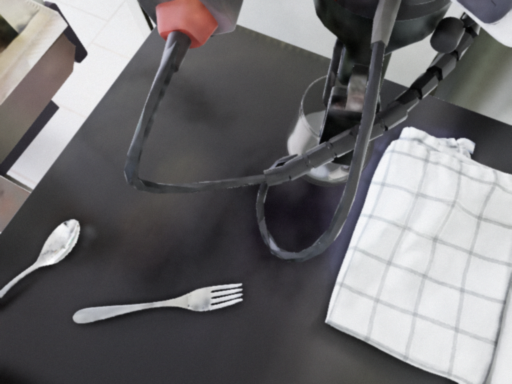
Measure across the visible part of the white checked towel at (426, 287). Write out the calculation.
Real size ~ 21.5 cm
Edges: (401, 359), (472, 160)
Apparent size = sqrt((472 - 401)**2 + (359 - 160)**2) = 211 px
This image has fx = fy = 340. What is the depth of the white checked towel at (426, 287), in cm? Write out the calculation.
Depth = focal length * real size / apparent size = 340 * 21.5 / 211 = 34.6 cm
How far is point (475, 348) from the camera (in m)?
0.300
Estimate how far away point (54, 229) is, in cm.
38.6
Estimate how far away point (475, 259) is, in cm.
33.6
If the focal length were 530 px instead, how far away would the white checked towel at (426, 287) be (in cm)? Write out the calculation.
Depth = focal length * real size / apparent size = 530 * 21.5 / 211 = 54.0 cm
